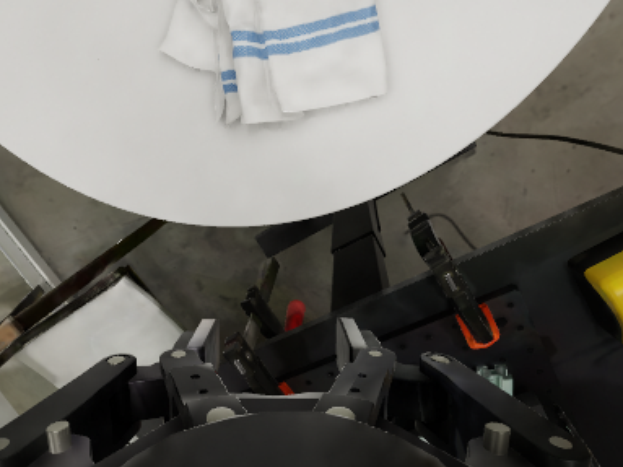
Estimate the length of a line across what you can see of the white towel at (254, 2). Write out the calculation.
Physical size: about 20.7 cm
Endpoints: (177, 2), (375, 2)
Size in pixels = 375 - 177 = 198 px
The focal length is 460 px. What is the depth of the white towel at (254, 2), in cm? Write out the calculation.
Distance from the camera = focal length * physical size / size in pixels = 460 * 20.7 / 198 = 48.1 cm
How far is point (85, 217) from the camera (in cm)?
140.0
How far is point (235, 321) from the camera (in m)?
1.459
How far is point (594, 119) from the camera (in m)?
1.102
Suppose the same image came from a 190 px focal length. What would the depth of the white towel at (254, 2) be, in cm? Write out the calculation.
Distance from the camera = focal length * physical size / size in pixels = 190 * 20.7 / 198 = 19.9 cm
